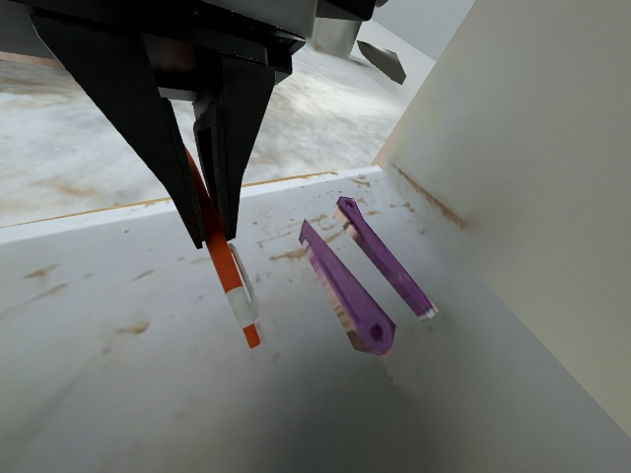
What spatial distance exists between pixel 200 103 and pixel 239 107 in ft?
0.139

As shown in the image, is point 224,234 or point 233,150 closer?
point 233,150

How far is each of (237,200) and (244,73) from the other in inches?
2.04

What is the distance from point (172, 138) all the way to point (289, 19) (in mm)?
64

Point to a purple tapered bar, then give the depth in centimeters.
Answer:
[373, 326], 13.6 centimeters

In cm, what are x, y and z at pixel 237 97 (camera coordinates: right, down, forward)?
(-3.0, -5.2, 7.6)

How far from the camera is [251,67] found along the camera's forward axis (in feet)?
0.243

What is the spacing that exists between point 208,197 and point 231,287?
57 mm

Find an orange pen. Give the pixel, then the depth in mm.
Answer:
(243, 311), 96 mm

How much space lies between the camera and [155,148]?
0.229 ft

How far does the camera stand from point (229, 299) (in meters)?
0.099

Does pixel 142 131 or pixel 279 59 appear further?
pixel 279 59

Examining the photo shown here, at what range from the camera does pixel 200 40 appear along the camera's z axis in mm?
64

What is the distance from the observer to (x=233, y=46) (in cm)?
6.9

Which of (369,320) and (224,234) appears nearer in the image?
(224,234)

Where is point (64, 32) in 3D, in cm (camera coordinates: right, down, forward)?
(-6.1, -5.0, 4.9)

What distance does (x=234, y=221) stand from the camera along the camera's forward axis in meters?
0.108

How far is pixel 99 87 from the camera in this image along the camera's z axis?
56 mm

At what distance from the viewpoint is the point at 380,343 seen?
13.1cm
